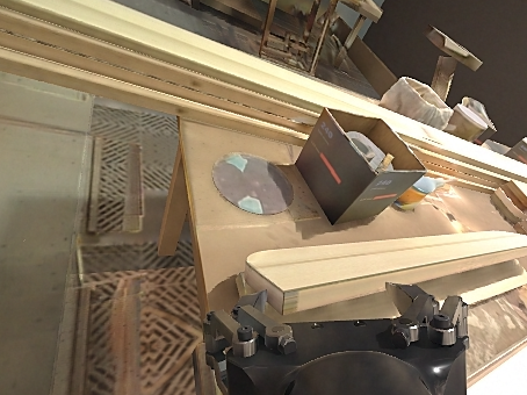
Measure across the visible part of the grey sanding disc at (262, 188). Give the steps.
Real size: about 12.2 cm
Edge pixels: (213, 164), (291, 203)
Size in the image = sqrt((291 - 213)^2 + (203 - 164)^2) = 87 px
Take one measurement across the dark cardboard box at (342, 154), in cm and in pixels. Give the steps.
Real size: about 18.0 cm
Edge pixels: (315, 122), (388, 206)
Size in the image = sqrt((388 - 315)^2 + (206 - 122)^2) = 111 px
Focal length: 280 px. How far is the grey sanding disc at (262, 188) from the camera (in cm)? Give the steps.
Depth = focal length * real size / size in the image = 280 * 12.2 / 87 = 39.3 cm
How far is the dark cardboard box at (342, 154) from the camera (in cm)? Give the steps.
Depth = focal length * real size / size in the image = 280 * 18.0 / 111 = 45.4 cm
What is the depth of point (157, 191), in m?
1.220
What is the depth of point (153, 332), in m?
0.880
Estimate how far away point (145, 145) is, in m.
1.349
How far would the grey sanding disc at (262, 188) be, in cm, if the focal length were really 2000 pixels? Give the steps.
Depth = focal length * real size / size in the image = 2000 * 12.2 / 87 = 280.5 cm
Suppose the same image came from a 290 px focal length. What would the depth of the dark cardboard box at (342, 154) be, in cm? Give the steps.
Depth = focal length * real size / size in the image = 290 * 18.0 / 111 = 47.0 cm
